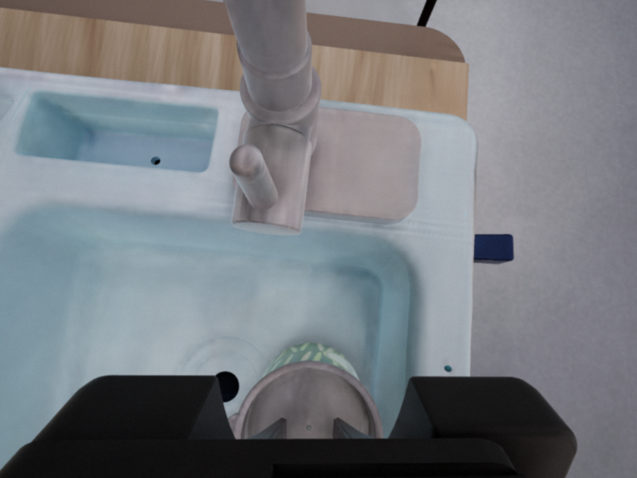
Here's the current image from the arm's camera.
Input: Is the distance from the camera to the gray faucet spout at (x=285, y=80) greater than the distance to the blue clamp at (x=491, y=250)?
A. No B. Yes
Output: A.
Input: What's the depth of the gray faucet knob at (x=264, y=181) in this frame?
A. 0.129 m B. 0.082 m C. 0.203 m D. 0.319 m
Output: B.
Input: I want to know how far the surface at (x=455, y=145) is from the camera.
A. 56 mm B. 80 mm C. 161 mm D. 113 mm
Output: C.
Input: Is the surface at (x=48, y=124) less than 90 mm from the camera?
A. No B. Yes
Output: A.
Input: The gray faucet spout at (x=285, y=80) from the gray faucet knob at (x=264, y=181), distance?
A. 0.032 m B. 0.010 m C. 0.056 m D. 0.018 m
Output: A.
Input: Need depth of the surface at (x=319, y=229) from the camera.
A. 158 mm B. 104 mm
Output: A.
